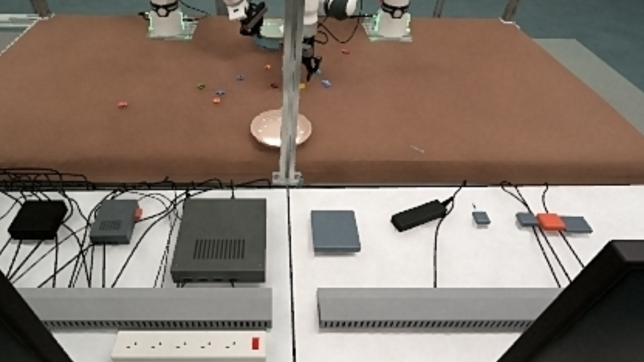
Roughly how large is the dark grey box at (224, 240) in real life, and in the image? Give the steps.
True size ~ 21.2 cm
Endpoints: (176, 240), (266, 240)
Apparent size = 266 - 176 = 90 px
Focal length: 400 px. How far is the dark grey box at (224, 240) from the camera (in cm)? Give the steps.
Depth = focal length * true size / apparent size = 400 * 21.2 / 90 = 94.2 cm
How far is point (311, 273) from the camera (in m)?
0.94
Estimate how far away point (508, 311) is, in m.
0.83
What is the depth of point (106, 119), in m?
1.36
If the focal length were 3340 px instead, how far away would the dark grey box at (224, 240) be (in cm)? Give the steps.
Depth = focal length * true size / apparent size = 3340 * 21.2 / 90 = 786.8 cm
